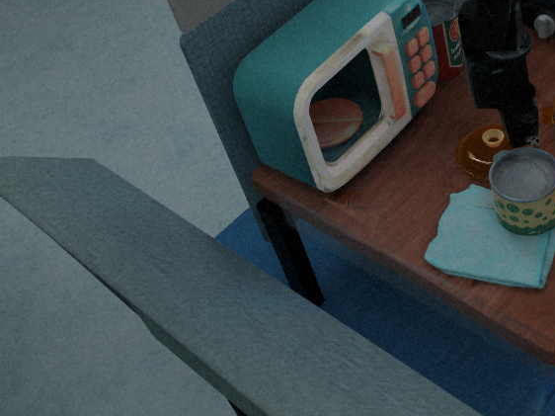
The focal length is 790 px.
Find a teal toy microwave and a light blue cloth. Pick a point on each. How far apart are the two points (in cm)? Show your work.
Teal toy microwave: at (341, 54), depth: about 78.0 cm
Light blue cloth: at (478, 232), depth: about 76.6 cm
Gap in the image plane: about 22.0 cm
Depth gap = 78.0 - 76.6 = 1.4 cm
Total distance = sqrt(gap in the image plane^2 + depth gap^2) = sqrt(22.0^2 + 1.4^2) = 22.0 cm
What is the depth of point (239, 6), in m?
0.822
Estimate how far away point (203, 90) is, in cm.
82.1
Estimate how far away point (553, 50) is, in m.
0.971
